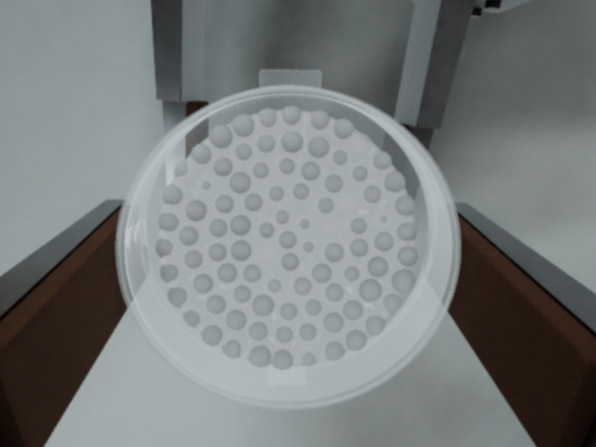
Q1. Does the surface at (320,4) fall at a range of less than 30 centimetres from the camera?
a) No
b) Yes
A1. b

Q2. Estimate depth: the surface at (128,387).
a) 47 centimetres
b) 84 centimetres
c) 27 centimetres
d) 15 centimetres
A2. d

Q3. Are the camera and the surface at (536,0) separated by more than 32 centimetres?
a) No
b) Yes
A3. a

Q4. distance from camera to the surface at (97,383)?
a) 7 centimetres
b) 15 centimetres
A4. b

